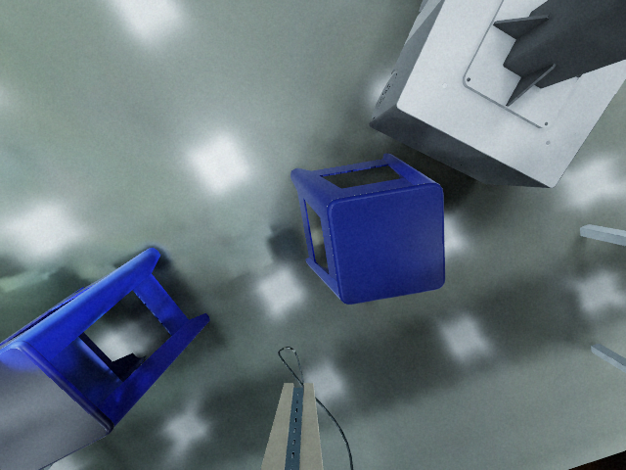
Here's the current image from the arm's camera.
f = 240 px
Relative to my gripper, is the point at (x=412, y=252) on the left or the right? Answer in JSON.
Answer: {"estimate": "right"}
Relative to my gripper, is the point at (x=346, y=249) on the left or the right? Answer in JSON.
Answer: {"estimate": "right"}
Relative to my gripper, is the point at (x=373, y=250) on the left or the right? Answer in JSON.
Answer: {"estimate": "right"}
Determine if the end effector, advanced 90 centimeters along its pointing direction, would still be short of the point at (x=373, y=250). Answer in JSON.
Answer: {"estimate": false}
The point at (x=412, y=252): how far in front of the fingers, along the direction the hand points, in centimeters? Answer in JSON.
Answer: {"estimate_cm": 39.4}
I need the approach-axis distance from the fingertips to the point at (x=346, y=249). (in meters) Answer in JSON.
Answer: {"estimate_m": 0.386}
